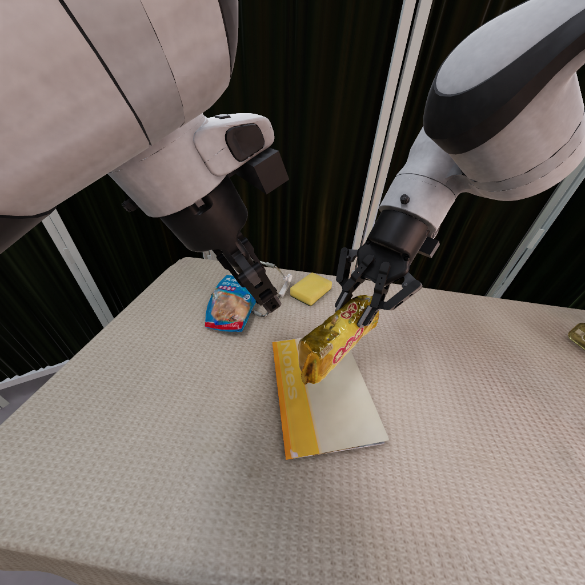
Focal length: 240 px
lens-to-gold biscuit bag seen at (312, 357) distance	13 inches
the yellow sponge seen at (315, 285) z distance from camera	25 inches
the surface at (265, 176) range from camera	8 inches
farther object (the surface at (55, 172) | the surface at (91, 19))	The surface at (55, 172)
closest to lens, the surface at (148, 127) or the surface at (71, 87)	The surface at (71, 87)
